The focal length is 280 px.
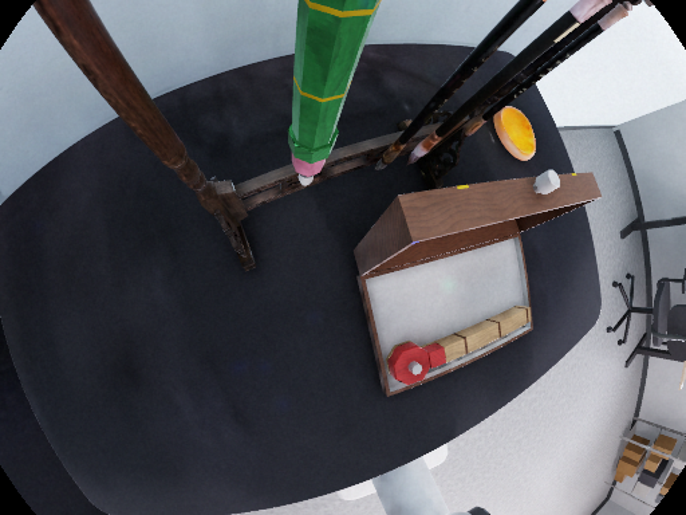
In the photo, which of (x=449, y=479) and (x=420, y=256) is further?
(x=449, y=479)

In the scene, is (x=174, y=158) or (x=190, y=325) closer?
(x=174, y=158)

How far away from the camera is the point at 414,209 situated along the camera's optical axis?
165mm

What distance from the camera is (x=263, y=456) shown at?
30.0cm

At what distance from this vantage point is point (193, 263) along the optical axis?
29.9 centimetres

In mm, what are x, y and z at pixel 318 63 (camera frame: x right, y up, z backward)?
(-7, 57, -68)

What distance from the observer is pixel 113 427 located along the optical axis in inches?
10.14

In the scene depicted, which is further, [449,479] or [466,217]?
[449,479]

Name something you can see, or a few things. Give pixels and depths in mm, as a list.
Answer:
- round dish (515, 130): 389 mm
- case (422, 244): 328 mm
- flat wooden toy (407, 368): 305 mm
- black hanging brush (554, 61): 115 mm
- dark wooden brush stand (107, 75): 44 mm
- thick green cylinder (326, 51): 62 mm

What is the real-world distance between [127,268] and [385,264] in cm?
32.8

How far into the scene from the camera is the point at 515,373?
1.231 ft

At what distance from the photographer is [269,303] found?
1.028 ft

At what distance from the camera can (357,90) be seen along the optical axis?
34.5 cm

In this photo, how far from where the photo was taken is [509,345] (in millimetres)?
374

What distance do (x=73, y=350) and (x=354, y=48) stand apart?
49.0cm

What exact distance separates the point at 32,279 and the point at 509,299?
2.520ft

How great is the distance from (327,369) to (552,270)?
1.381 feet

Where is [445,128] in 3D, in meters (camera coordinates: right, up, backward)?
(0.084, 0.106, -0.199)
